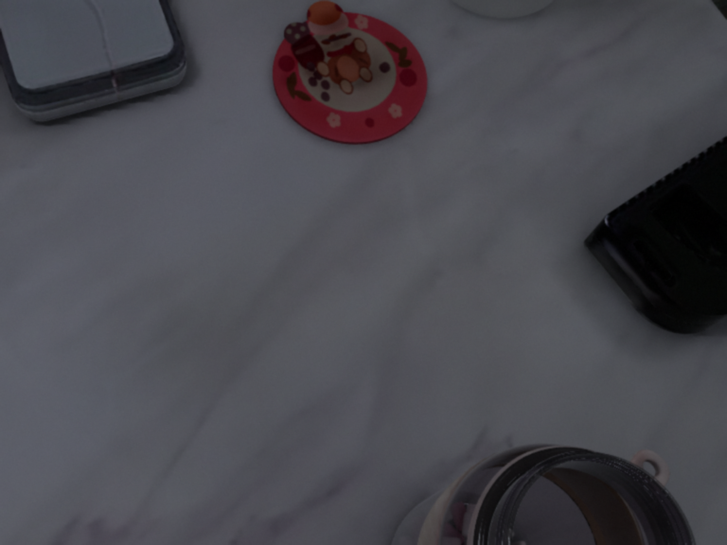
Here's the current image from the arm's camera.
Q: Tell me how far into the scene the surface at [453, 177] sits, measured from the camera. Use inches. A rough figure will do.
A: 20 inches or so.
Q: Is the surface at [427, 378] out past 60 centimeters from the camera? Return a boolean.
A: false
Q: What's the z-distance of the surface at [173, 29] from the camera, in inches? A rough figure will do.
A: I'd estimate 20 inches.
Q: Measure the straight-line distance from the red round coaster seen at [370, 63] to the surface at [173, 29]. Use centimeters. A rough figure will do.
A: Around 14 centimeters.
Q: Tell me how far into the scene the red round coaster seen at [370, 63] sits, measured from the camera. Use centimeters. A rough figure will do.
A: That's 53 centimeters.
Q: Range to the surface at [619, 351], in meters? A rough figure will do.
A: The camera is 0.47 meters from the surface at [619, 351].
